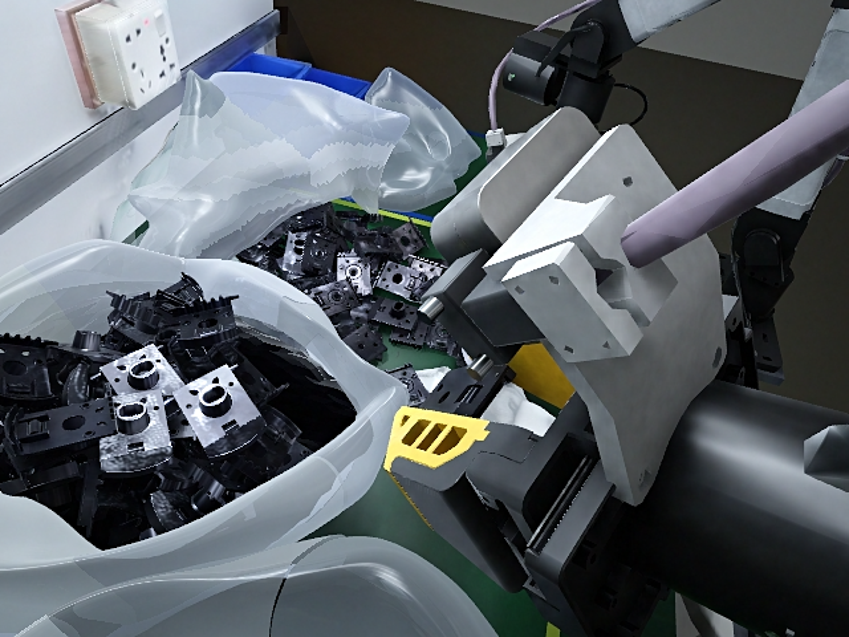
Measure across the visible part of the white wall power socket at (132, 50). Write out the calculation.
Actual size ≈ 9.1 cm
Opposite edges: (88, 64), (173, 39)
Size in the image = √((173 - 88)² + (64 - 39)²) = 89 px
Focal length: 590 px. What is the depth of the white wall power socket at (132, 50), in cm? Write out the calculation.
Distance from the camera = focal length · actual size / size in the image = 590 · 9.1 / 89 = 60.3 cm
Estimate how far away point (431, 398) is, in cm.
25.2
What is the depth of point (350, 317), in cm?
63.1
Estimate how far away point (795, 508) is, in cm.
12.1
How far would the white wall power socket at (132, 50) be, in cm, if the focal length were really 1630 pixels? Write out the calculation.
Distance from the camera = focal length · actual size / size in the image = 1630 · 9.1 / 89 = 166.7 cm
